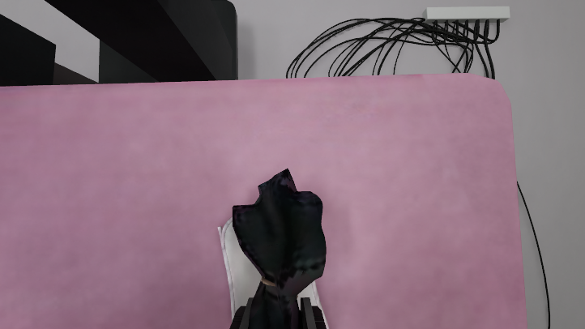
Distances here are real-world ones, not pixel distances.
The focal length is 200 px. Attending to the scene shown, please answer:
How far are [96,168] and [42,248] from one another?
0.095 meters

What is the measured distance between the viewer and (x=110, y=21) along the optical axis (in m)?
0.260

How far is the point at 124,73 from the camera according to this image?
780mm

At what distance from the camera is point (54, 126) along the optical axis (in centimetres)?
19.7

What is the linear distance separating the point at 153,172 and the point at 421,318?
311mm

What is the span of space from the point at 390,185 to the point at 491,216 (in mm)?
109

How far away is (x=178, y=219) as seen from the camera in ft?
0.659

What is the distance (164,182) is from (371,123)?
0.224 metres

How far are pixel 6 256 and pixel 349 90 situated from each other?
0.389 metres

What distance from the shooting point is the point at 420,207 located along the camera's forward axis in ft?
0.701

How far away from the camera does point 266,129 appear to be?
0.682 ft

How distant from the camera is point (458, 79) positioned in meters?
0.220

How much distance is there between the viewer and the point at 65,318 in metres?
0.193

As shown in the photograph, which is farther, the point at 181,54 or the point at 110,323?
the point at 181,54

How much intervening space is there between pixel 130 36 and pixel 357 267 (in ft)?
1.451

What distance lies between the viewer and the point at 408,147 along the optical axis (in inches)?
8.45

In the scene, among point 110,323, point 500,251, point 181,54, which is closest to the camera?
point 110,323

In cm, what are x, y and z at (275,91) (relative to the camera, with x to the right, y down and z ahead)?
(-1.9, -7.7, 20.9)

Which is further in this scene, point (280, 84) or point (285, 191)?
point (280, 84)

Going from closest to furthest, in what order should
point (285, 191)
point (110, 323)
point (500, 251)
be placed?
1. point (285, 191)
2. point (110, 323)
3. point (500, 251)

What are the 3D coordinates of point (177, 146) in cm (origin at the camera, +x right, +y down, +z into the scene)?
(-12.0, -1.9, 20.3)

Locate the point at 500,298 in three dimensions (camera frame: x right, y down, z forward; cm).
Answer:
(21.0, 13.6, 21.5)

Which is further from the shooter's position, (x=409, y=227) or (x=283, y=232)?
(x=409, y=227)
